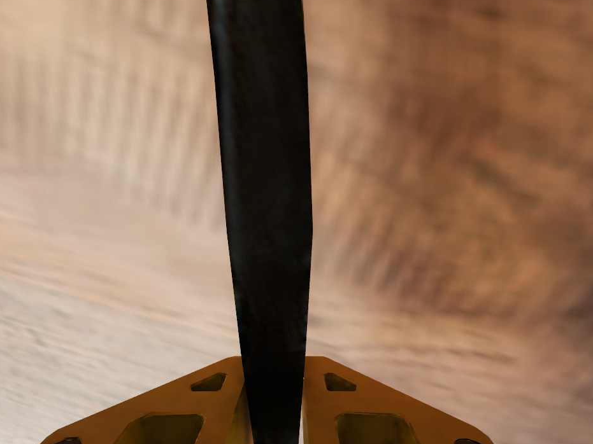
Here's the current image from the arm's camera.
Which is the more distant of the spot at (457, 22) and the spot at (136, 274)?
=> The spot at (136, 274).
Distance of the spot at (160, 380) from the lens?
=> 136mm.
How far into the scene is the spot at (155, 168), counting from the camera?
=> 99mm.
